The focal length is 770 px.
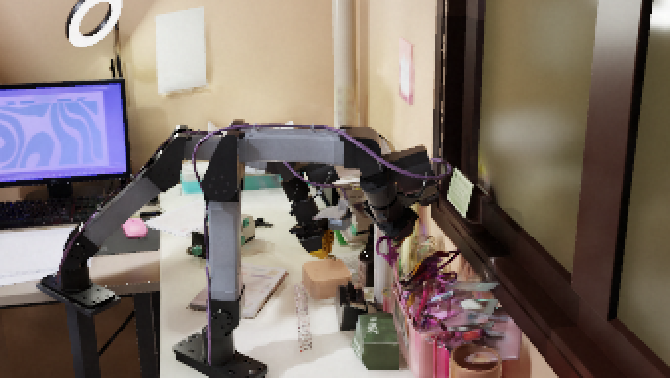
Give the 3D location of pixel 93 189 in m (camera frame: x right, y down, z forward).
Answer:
(-0.742, 0.000, 2.362)

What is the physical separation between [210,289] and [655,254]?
755 millimetres

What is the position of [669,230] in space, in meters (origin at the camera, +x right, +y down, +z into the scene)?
(0.417, 0.051, 0.980)

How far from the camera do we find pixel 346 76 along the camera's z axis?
2.306 meters

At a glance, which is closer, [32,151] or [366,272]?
[366,272]

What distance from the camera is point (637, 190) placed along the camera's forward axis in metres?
1.041

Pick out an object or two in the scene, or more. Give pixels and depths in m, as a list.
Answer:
- green box (372, 337): 1.486 m
- pink organiser (429, 349): 1.435 m
- computer monitor (34, 117): 2.172 m
- black keyboard (72, 208): 2.188 m

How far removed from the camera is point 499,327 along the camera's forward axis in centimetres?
135.3

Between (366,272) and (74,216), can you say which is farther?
(74,216)

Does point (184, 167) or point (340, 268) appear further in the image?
point (184, 167)

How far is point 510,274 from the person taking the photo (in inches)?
54.34

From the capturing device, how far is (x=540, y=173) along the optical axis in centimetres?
132.8

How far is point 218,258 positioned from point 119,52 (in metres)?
1.094

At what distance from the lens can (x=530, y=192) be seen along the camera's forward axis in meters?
1.374

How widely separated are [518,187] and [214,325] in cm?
61.0

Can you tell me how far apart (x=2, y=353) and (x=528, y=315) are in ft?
6.338

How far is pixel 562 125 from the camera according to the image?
123.4cm

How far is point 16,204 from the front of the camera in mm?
2194
